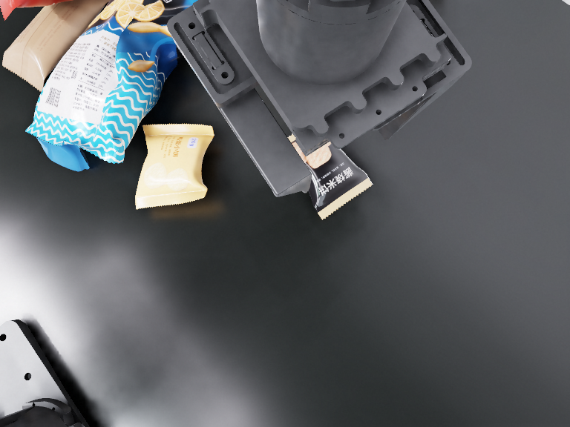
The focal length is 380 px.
hey which is further back, the small yellow snack packet at (175, 163) or the point at (251, 115)
=> the small yellow snack packet at (175, 163)
How far does the camera sit from the point at (519, 248)?
=> roughly 12.2 inches
What's the distance from my viewpoint to the point at (136, 199)?
=> roughly 12.9 inches
At what distance from the camera does the point at (154, 148) appear?
=> roughly 12.9 inches
